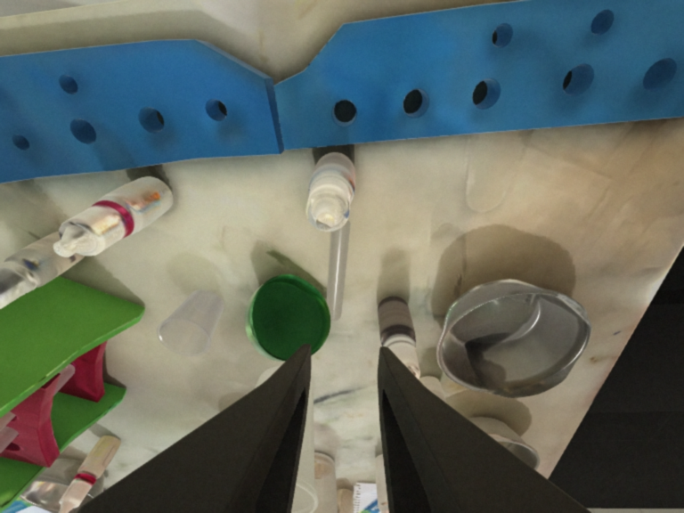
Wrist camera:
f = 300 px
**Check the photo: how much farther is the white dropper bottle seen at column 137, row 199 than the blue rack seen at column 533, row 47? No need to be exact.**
Approximately 3 cm.

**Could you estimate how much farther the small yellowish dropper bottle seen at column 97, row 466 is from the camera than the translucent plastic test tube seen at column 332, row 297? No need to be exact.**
Approximately 10 cm.

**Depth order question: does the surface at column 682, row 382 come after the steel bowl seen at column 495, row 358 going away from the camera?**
Yes.

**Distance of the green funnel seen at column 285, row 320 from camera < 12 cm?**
No.

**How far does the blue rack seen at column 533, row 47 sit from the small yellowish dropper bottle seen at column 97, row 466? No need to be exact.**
Approximately 47 cm.

